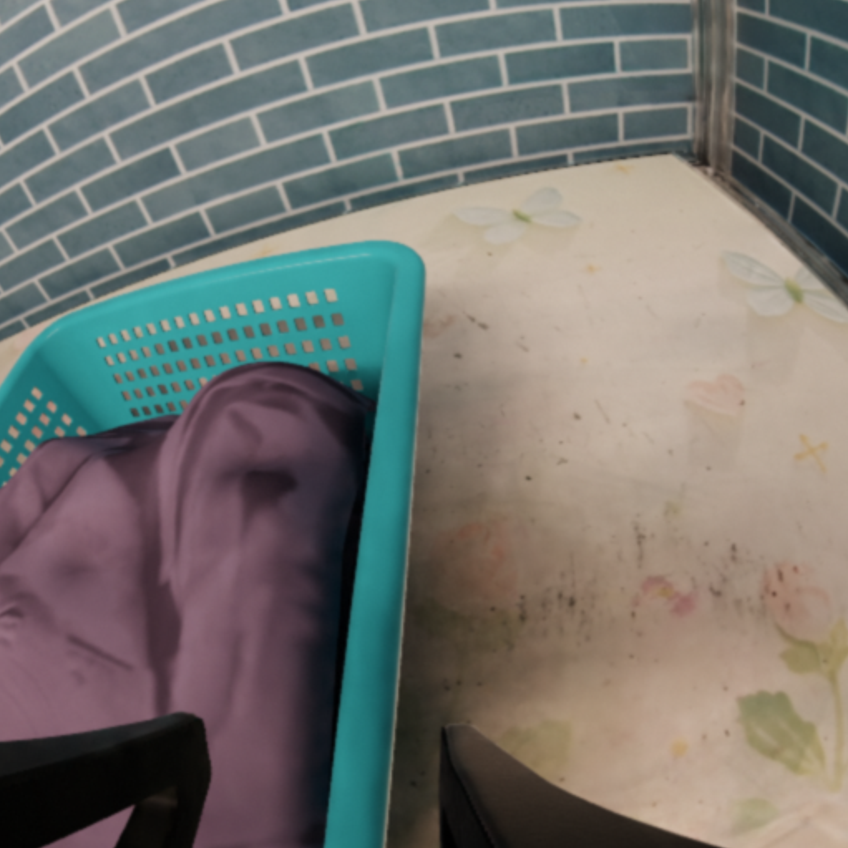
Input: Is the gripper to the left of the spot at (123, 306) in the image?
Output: no
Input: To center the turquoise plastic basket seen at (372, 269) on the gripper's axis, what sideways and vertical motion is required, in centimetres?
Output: Move 0.4 centimetres to the left and 12.2 centimetres up.
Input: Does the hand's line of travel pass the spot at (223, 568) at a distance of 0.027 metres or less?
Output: no
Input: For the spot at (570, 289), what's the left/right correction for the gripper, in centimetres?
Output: About 12.8 centimetres to the right.
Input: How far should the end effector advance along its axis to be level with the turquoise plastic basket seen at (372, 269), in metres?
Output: Around 0.180 metres to go.
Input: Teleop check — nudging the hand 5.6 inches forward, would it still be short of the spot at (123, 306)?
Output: yes
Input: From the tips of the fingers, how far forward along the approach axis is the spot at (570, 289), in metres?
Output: I'd say 0.294 metres.
